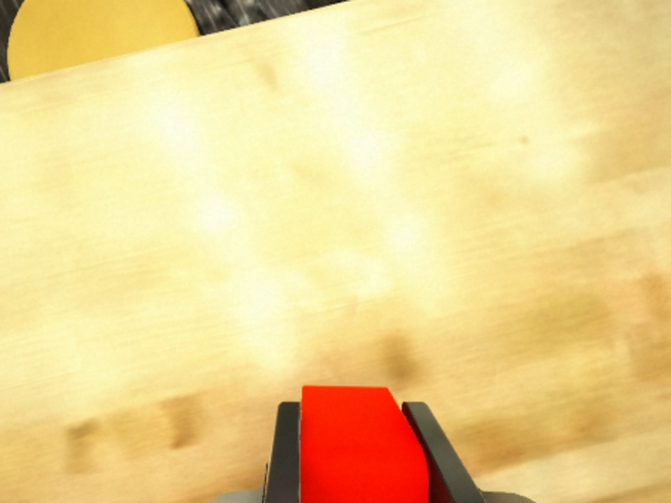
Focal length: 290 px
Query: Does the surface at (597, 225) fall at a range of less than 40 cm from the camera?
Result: Yes.
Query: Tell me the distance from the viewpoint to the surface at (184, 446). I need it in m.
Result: Estimated at 0.143 m.
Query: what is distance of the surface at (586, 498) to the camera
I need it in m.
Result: It's roughly 0.161 m from the lens.
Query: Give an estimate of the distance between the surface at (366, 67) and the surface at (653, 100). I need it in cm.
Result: My estimate is 15.1 cm.
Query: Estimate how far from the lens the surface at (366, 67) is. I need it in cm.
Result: It's about 15.4 cm away.
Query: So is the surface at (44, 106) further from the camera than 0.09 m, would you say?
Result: Yes.
